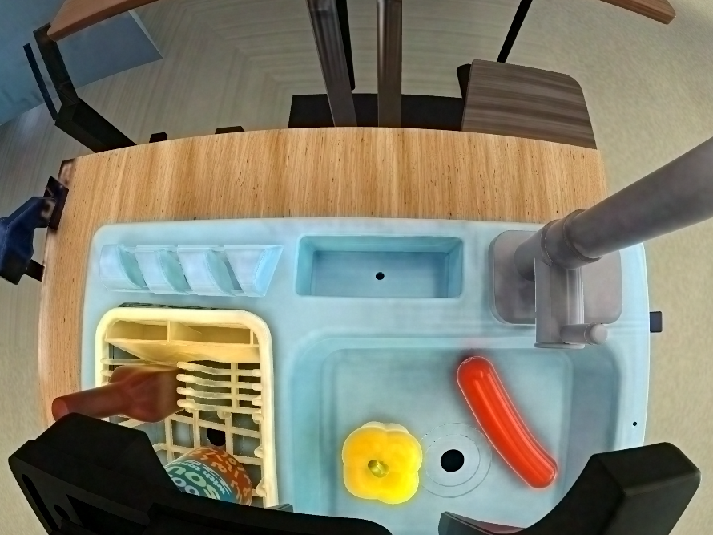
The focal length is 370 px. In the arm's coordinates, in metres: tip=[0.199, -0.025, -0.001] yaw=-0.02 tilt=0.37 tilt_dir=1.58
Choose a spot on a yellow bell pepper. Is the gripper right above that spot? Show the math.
Yellow bell pepper: at (370, 451)
Where the gripper would land: (370, 473)
Gap right in the picture ≈ 0.000 m
Gap up in the picture ≈ 0.014 m
Picture right, in the arm's axes = (cos(yaw), sin(yaw)) = (cos(-0.02), sin(-0.02)) = (1.000, -0.020)
Picture up, in the arm's axes = (-sin(yaw), cos(yaw)) = (0.020, 1.000)
Move = gap right × picture right + gap up × picture up = 0.000 × (1.000, -0.020) + 0.014 × (0.020, 1.000) = (0.000, 0.014) m
Target = tip + move = (0.199, -0.025) + (0.000, 0.014) = (0.199, -0.011) m
Length of the move = √(0.000² + 0.014²) = 0.014 m
Lined up (within 0.02 m)? 0.014 < 0.02, so yes
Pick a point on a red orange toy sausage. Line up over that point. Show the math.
Red orange toy sausage: at (502, 428)
Where the gripper would land: (370, 473)
Gap right in the picture ≈ 0.085 m
Gap up in the picture ≈ 0.021 m
Picture right, in the arm's axes = (cos(yaw), sin(yaw)) = (cos(-0.02), sin(-0.02)) = (1.000, -0.020)
Picture up, in the arm's axes = (-sin(yaw), cos(yaw)) = (0.020, 1.000)
Move = gap right × picture right + gap up × picture up = 0.085 × (1.000, -0.020) + 0.021 × (0.020, 1.000) = (0.085, 0.019) m
Target = tip + move = (0.199, -0.025) + (0.085, 0.019) = (0.284, -0.006) m
Length of the move = √(0.085² + 0.019²) = 0.087 m
Already lined up (within 0.02 m)? 0.087 ≥ 0.02, so no
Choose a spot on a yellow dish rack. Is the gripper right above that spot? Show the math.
Yellow dish rack: at (155, 332)
Where the gripper would land: (370, 473)
Gap right in the picture ≈ -0.163 m
Gap up in the picture ≈ 0.068 m
Picture right, in the arm's axes = (cos(yaw), sin(yaw)) = (cos(-0.02), sin(-0.02)) = (1.000, -0.020)
Picture up, in the arm's axes = (-sin(yaw), cos(yaw)) = (0.020, 1.000)
Move = gap right × picture right + gap up × picture up = -0.163 × (1.000, -0.020) + 0.068 × (0.020, 1.000) = (-0.162, 0.071) m
Target = tip + move = (0.199, -0.025) + (-0.162, 0.071) = (0.037, 0.046) m
Length of the move = √((-0.162)² + 0.071²) = 0.177 m
Lined up (within 0.02 m)? 0.177 ≥ 0.02, so no
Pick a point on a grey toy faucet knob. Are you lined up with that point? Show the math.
Grey toy faucet knob: at (578, 336)
Where the gripper would land: (370, 473)
Gap right in the picture ≈ 0.078 m
Gap up in the picture ≈ 0.083 m
Picture right, in the arm's axes = (cos(yaw), sin(yaw)) = (cos(-0.02), sin(-0.02)) = (1.000, -0.020)
Picture up, in the arm's axes = (-sin(yaw), cos(yaw)) = (0.020, 1.000)
Move = gap right × picture right + gap up × picture up = 0.078 × (1.000, -0.020) + 0.083 × (0.020, 1.000) = (0.080, 0.081) m
Target = tip + move = (0.199, -0.025) + (0.080, 0.081) = (0.279, 0.056) m
Length of the move = √(0.080² + 0.081²) = 0.114 m
Lined up (within 0.02 m)? 0.114 ≥ 0.02, so no
